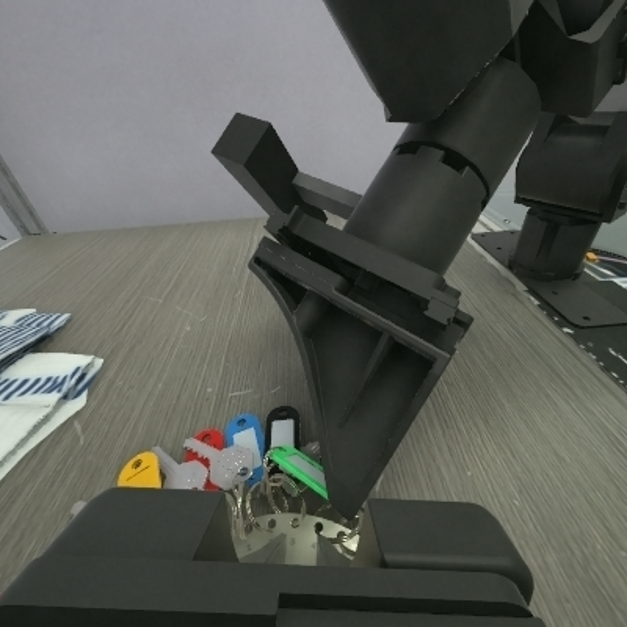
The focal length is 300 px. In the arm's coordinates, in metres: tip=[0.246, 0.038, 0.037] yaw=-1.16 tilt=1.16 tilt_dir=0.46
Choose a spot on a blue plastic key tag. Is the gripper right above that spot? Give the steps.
Blue plastic key tag: pixel (253, 438)
Where the gripper would land: (303, 548)
Error right in the picture ≈ -0.037 m
Error up in the picture ≈ 0.059 m
Picture right, in the arm's axes = (cos(yaw), sin(yaw)) = (cos(-1.16), sin(-1.16)) = (0.399, -0.917)
Picture up, in the arm's axes = (-sin(yaw), cos(yaw)) = (0.917, 0.399)
Move = error right × picture right + error up × picture up = -0.037 × (0.399, -0.917) + 0.059 × (0.917, 0.399) = (0.039, 0.057) m
Target = tip + move = (0.246, 0.038) + (0.039, 0.057) = (0.285, 0.095) m
Length of the move = √(0.039² + 0.057²) = 0.069 m
Lined up (within 0.02 m)? 0.069 ≥ 0.02, so no
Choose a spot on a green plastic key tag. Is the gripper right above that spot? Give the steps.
Green plastic key tag: pixel (290, 463)
Where the gripper would land: (303, 548)
Error right in the picture ≈ -0.006 m
Error up in the picture ≈ 0.027 m
Picture right, in the arm's axes = (cos(yaw), sin(yaw)) = (cos(-1.16), sin(-1.16)) = (0.399, -0.917)
Picture up, in the arm's axes = (-sin(yaw), cos(yaw)) = (0.917, 0.399)
Move = error right × picture right + error up × picture up = -0.006 × (0.399, -0.917) + 0.027 × (0.917, 0.399) = (0.022, 0.016) m
Target = tip + move = (0.246, 0.038) + (0.022, 0.016) = (0.268, 0.054) m
Length of the move = √(0.022² + 0.016²) = 0.027 m
Lined up (within 0.02 m)? 0.027 ≥ 0.02, so no
